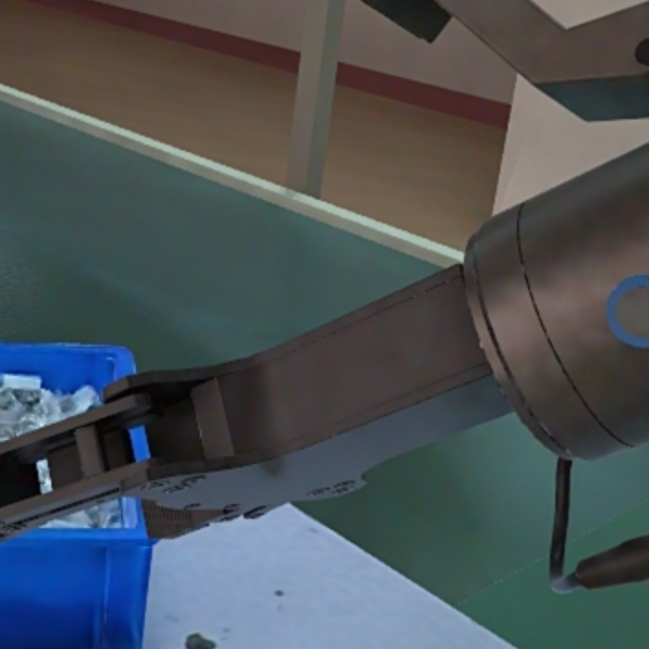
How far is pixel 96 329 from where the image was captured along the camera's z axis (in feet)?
3.326

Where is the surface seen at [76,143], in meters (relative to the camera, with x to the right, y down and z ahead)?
(-0.353, -0.257, 1.645)

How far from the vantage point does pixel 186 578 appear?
0.577 meters

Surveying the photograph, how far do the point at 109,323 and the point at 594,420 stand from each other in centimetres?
82.9

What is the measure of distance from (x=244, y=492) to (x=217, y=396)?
0.115 ft

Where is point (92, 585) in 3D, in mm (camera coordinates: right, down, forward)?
(-99, 111, 499)

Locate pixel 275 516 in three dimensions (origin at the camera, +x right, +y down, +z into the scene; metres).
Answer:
(-0.027, 0.103, 0.642)

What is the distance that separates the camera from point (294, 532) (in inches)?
24.80

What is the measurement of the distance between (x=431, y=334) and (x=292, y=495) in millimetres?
86

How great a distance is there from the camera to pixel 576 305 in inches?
9.00

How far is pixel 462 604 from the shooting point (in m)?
0.681

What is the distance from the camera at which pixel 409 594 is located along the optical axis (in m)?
0.593

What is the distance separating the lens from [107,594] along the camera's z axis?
19.66 inches

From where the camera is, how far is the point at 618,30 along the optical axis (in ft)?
0.815

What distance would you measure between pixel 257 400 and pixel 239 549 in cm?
34.9

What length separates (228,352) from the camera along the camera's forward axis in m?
1.002
